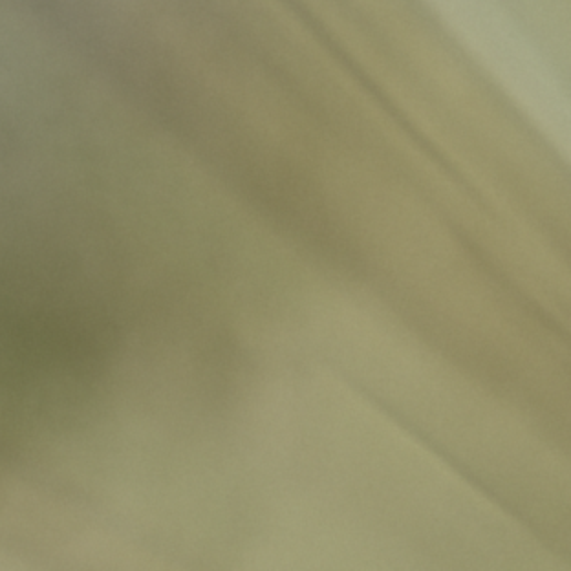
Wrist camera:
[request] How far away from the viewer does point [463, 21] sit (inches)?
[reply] 7.4 inches.
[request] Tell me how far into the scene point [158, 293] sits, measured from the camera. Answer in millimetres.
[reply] 191 millimetres or so.
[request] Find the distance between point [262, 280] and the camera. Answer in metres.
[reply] 0.195 metres, roughly.
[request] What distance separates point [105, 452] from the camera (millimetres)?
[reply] Around 200 millimetres.
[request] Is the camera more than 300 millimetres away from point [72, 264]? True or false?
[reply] false
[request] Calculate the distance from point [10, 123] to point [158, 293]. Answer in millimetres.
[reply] It's about 38 millimetres.
